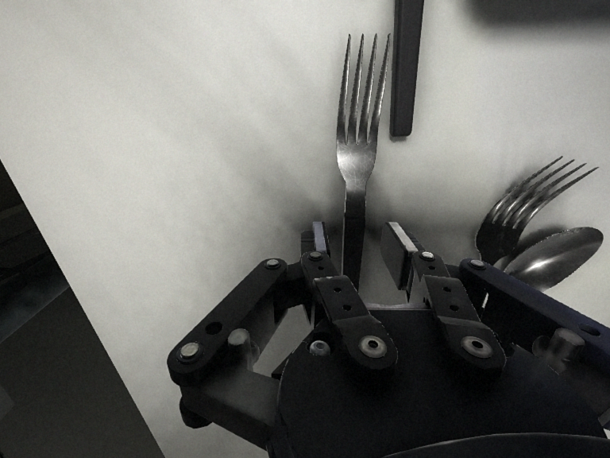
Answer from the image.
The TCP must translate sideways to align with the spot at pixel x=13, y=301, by 31.7 centimetres left.
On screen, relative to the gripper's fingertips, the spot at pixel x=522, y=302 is lower.
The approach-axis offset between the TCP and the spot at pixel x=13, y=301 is 7.5 centimetres.
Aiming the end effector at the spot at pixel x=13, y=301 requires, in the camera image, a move down.
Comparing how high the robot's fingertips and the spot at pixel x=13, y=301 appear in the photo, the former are higher.
